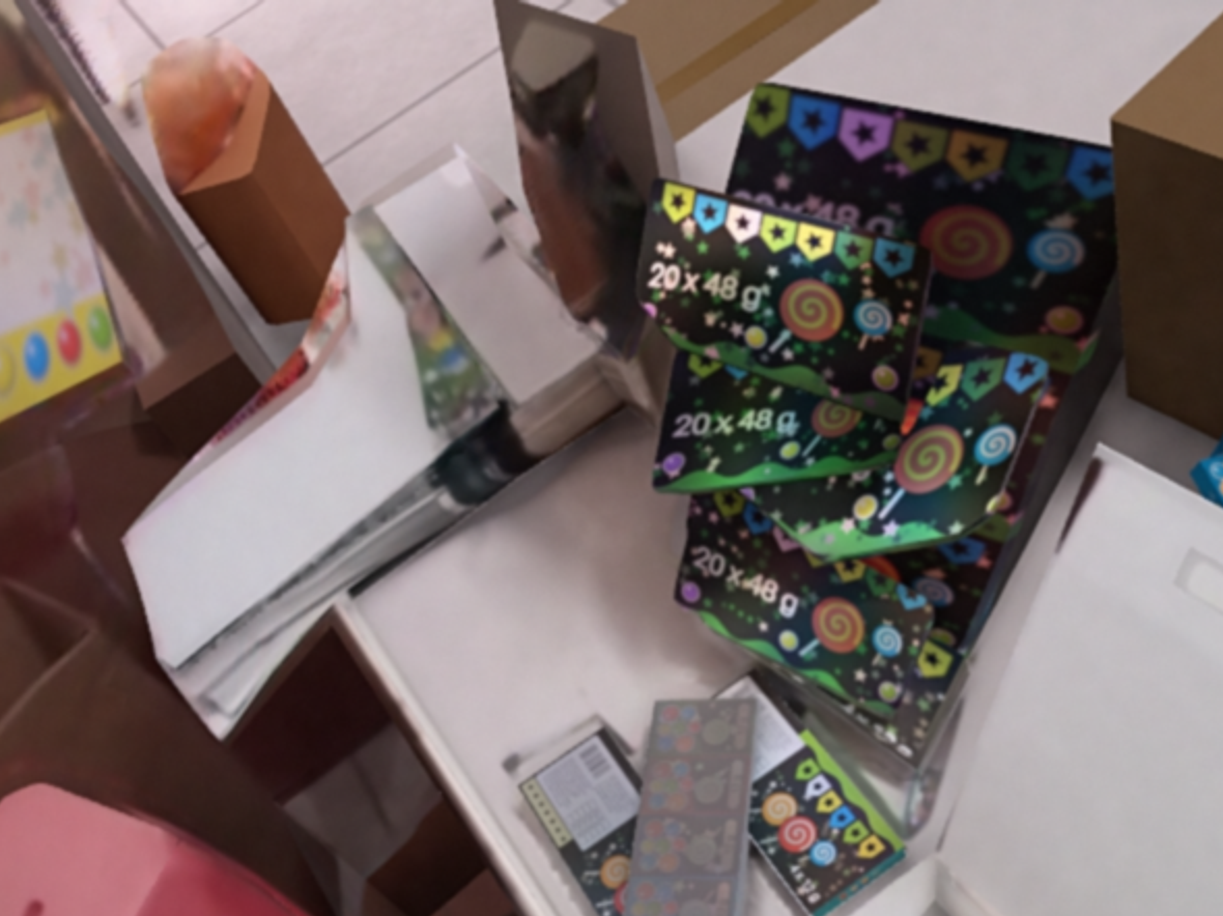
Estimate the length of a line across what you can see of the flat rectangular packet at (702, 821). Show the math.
Real size ≈ 8.1 cm
Endpoints: (638, 815), (748, 826)
Size in pixels = √((748 - 638)² + (826 - 815)²) = 111 px
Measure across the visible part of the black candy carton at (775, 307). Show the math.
Real size ≈ 11.9 cm
Endpoints: (758, 375), (801, 213)
Size in pixels = √((801 - 758)² + (375 - 213)²) = 168 px
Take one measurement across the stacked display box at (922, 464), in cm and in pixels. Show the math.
Real size ≈ 20.3 cm
Endpoints: (802, 547), (1046, 380)
Size in pixels = √((1046 - 802)² + (547 - 380)²) = 296 px
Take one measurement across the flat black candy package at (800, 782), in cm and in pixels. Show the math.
Real size ≈ 7.5 cm
Endpoints: (748, 822), (832, 759)
Size in pixels = √((832 - 748)² + (822 - 759)²) = 105 px
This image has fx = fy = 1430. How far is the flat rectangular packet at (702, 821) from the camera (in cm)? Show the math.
Depth = focal length · real size / size in pixels = 1430 · 8.1 / 111 = 104.4 cm
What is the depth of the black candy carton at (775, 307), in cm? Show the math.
Depth = focal length · real size / size in pixels = 1430 · 11.9 / 168 = 101.3 cm
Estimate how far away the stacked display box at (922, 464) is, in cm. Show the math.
Depth = focal length · real size / size in pixels = 1430 · 20.3 / 296 = 98.1 cm
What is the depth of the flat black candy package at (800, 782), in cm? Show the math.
Depth = focal length · real size / size in pixels = 1430 · 7.5 / 105 = 102.1 cm
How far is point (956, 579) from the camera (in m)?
1.045
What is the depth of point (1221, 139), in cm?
88.9
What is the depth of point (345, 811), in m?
1.655
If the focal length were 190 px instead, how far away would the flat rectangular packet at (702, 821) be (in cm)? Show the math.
Depth = focal length · real size / size in pixels = 190 · 8.1 / 111 = 13.9 cm
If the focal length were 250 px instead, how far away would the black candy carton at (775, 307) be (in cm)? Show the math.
Depth = focal length · real size / size in pixels = 250 · 11.9 / 168 = 17.7 cm
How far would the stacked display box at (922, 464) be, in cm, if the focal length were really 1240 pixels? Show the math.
Depth = focal length · real size / size in pixels = 1240 · 20.3 / 296 = 85.0 cm
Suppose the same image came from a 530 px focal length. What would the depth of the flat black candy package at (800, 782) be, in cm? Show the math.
Depth = focal length · real size / size in pixels = 530 · 7.5 / 105 = 37.9 cm
